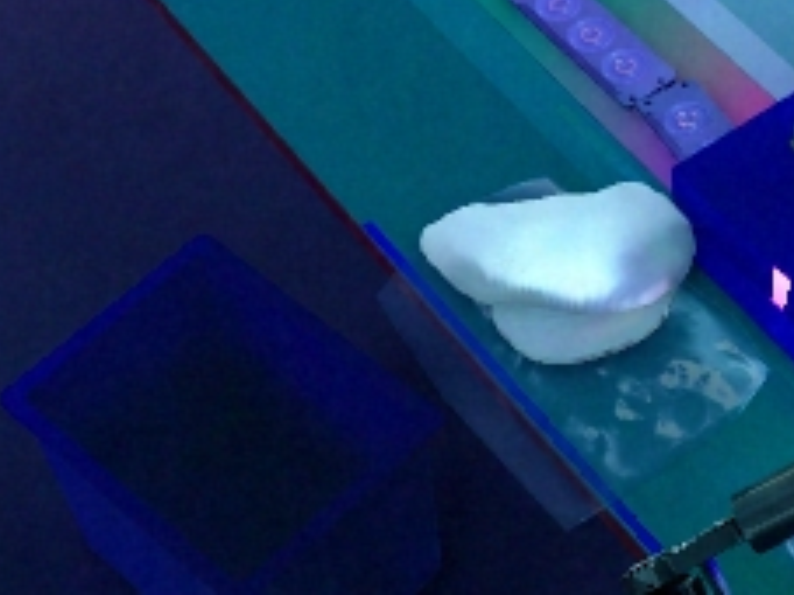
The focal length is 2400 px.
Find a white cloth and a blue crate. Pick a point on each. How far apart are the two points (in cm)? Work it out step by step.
White cloth: at (571, 302), depth ~ 242.9 cm
Blue crate: at (211, 474), depth ~ 321.4 cm
Offset across the image ~ 61.1 cm
Depth offset = 321.4 - 242.9 = 78.5 cm
Straight-line distance = sqrt(offset across the image**2 + depth offset**2) = sqrt(61.1**2 + 78.5**2) = 99.5 cm
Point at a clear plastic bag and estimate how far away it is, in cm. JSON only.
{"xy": [571, 421], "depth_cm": 235.8}
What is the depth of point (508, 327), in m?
2.427
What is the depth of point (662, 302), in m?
2.439
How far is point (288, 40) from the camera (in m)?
2.741
